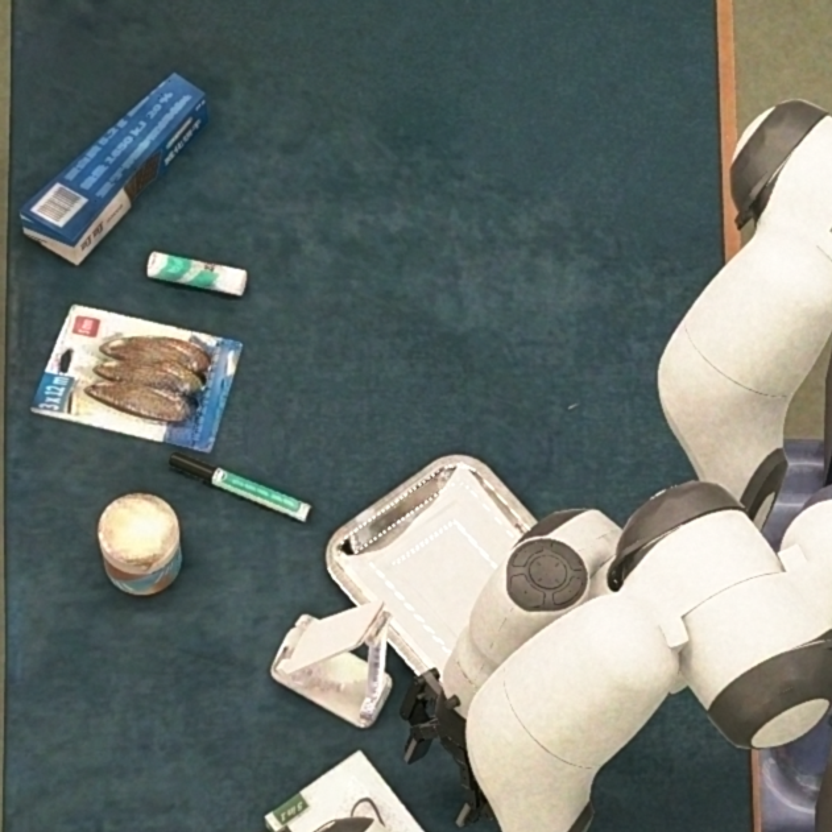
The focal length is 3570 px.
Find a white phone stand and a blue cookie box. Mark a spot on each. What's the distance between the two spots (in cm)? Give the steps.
White phone stand: pixel (347, 694), depth ≈ 330.6 cm
Blue cookie box: pixel (137, 145), depth ≈ 351.4 cm
Offset across the image ≈ 57.1 cm
Depth offset = 351.4 - 330.6 = 20.8 cm
Total distance = √(offset across the image² + depth offset²) = √(57.1² + 20.8²) = 60.8 cm
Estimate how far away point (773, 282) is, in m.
2.866
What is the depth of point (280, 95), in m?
3.605
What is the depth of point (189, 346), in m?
3.457
